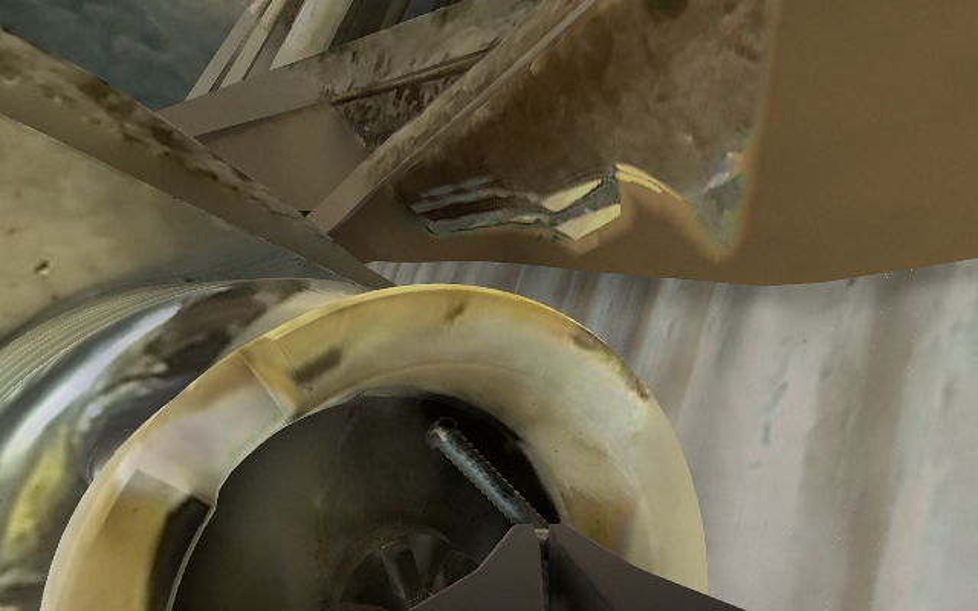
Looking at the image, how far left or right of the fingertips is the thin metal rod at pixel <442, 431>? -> 0.016 metres left
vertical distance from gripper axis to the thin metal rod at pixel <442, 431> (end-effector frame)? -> 0.017 metres up
